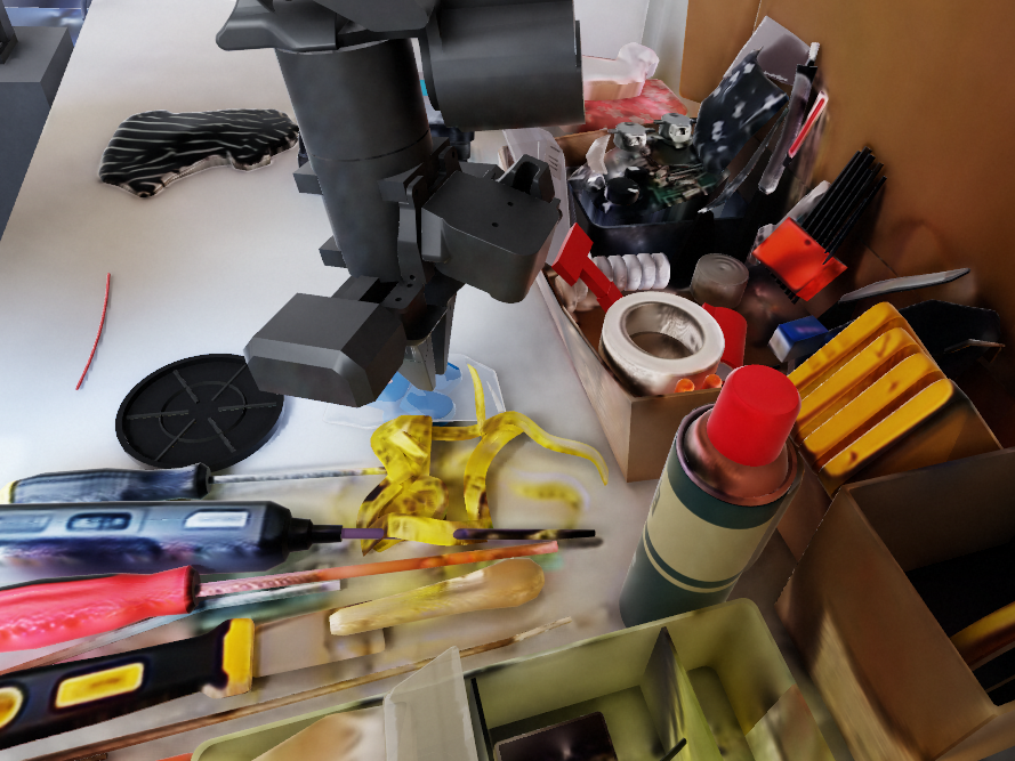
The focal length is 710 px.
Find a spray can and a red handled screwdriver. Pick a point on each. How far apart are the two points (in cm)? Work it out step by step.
Spray can: pixel (700, 553), depth ≈ 29.7 cm
Red handled screwdriver: pixel (91, 613), depth ≈ 31.6 cm
Offset in the image plane ≈ 26.9 cm
Depth offset = 31.6 - 29.7 = 1.9 cm
Distance = sqrt(offset in the image plane^2 + depth offset^2) = sqrt(26.9^2 + 1.9^2) = 27.0 cm
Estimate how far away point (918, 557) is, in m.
0.41
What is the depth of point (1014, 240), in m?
0.40
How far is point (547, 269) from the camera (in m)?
0.58
